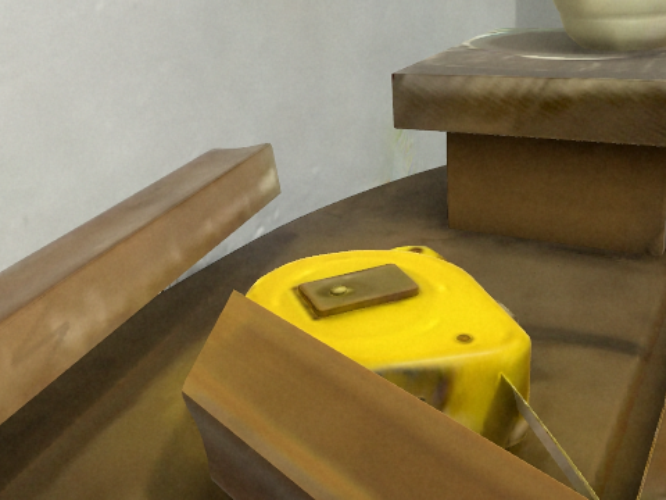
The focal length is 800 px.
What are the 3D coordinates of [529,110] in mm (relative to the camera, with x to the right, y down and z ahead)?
(96, -68, 395)

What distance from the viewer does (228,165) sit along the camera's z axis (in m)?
0.364

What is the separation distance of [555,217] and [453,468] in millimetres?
288

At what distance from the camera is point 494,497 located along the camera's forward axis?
0.520 ft

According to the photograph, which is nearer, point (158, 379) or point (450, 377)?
point (450, 377)

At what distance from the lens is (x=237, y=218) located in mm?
360

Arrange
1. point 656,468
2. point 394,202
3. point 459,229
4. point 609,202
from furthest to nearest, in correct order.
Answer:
1. point 394,202
2. point 459,229
3. point 609,202
4. point 656,468

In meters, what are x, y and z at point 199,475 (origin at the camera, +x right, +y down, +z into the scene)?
(-0.045, 0.076, 0.271)

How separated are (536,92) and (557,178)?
0.054 m

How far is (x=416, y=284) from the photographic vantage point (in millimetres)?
294

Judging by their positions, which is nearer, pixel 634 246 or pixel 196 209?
pixel 196 209

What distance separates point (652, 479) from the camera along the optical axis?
0.693 ft

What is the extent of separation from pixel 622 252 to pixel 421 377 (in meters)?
0.212

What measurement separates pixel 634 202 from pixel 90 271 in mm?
274

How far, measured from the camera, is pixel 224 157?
0.387 meters

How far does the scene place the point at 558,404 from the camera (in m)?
0.296

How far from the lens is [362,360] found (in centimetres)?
25.1
